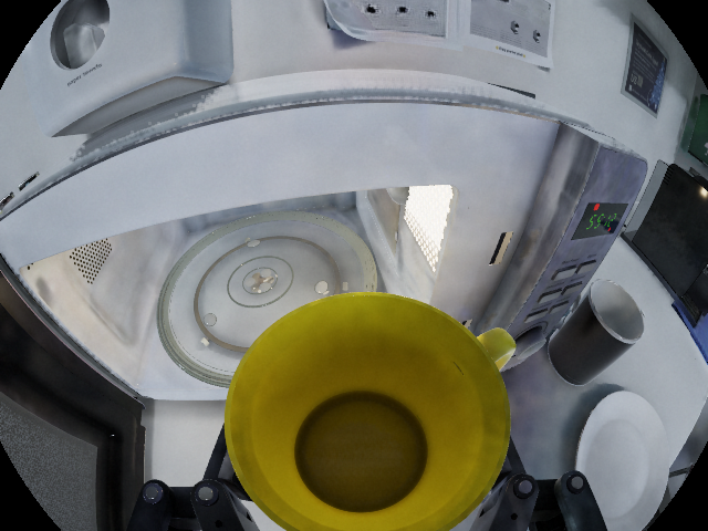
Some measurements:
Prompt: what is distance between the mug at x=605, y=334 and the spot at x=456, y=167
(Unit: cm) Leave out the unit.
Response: 24

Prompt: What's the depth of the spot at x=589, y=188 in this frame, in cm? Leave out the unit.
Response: 9

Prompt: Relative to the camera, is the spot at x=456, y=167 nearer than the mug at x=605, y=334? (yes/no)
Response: Yes.

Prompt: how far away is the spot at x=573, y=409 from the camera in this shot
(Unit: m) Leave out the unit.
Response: 0.21

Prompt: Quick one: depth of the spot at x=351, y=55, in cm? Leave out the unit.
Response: 28

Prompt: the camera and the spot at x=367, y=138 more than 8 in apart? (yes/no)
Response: No.

